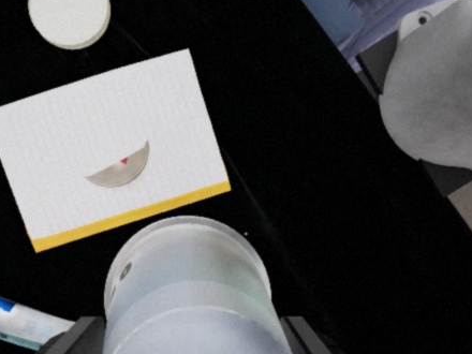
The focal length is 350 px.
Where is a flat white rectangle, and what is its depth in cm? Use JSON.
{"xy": [92, 141], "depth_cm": 34.3}
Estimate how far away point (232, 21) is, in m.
0.356
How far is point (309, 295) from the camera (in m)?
0.364
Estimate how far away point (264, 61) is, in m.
0.358
